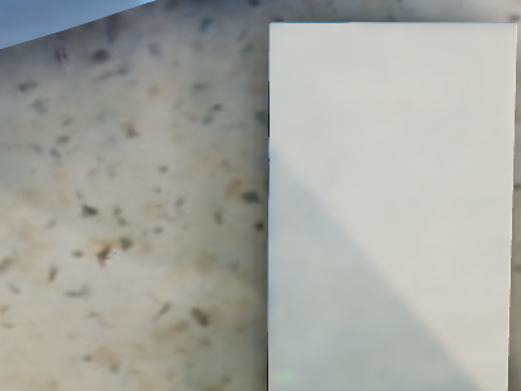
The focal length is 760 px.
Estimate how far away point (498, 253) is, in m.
0.099
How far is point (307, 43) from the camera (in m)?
0.098
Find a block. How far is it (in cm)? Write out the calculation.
Location: (392, 389)
Endpoints: (268, 262), (510, 267)
Apparent span = √((510 − 268)² + (267 − 262)²) = 242 px
Actual span ≈ 3.2 cm
Depth = focal length × actual span / apparent span = 760 × 3.2 / 242 = 10.0 cm
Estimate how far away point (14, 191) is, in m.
0.126
